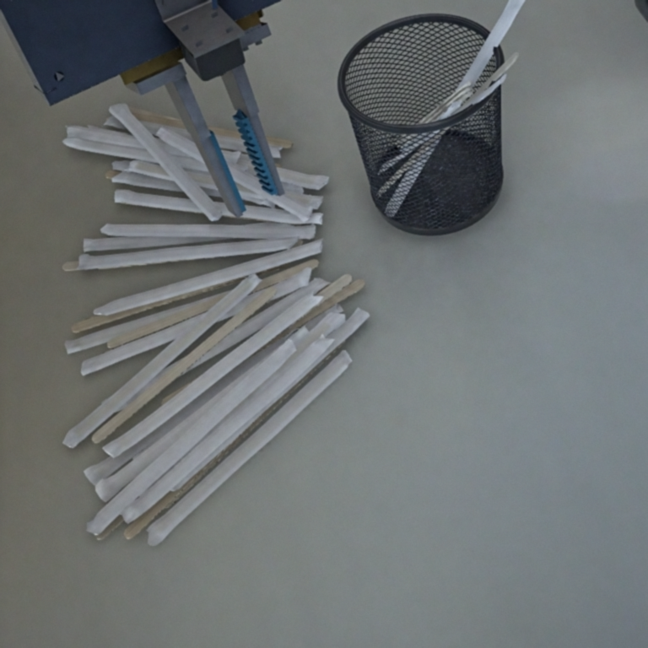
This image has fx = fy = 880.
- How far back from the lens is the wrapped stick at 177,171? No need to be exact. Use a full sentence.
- The depth of the wrapped stick at 177,171 is 60 centimetres.
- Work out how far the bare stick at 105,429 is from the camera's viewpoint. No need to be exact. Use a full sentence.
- The bare stick at 105,429 has a depth from the camera of 51 centimetres.
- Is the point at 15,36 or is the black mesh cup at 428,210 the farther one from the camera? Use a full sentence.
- Comparing the black mesh cup at 428,210 and the point at 15,36, the more distant object is the black mesh cup at 428,210.
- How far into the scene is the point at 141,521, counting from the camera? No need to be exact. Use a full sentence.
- The distance between the lens and the point at 141,521 is 47 centimetres.
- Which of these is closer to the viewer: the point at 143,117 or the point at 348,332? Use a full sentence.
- Of the point at 143,117 and the point at 348,332, the one in front from the camera's view is the point at 348,332.
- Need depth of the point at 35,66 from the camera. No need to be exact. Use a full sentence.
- The photo places the point at 35,66 at a depth of 41 centimetres.
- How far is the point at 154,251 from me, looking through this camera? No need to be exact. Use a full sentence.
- The distance between the lens and the point at 154,251 is 57 centimetres.
